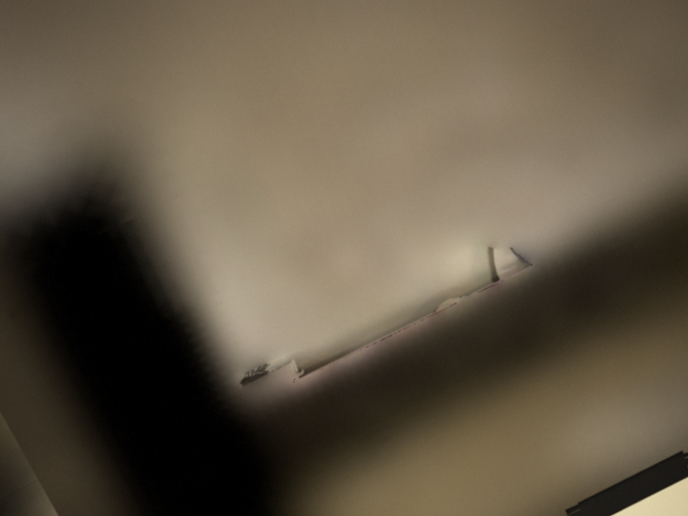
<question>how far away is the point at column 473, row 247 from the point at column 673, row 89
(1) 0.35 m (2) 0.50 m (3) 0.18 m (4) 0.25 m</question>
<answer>(2)</answer>
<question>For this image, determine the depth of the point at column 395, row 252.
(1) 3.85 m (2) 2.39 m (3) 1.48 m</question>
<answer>(1)</answer>
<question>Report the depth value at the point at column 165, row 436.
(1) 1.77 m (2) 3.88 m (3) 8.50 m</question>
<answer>(2)</answer>
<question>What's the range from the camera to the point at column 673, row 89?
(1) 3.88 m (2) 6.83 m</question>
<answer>(1)</answer>
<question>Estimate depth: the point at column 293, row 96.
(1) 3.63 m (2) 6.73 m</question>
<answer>(1)</answer>
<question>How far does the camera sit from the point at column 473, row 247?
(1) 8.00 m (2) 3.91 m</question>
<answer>(2)</answer>
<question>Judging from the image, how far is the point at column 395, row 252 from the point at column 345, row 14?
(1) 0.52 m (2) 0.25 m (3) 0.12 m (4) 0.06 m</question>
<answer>(1)</answer>
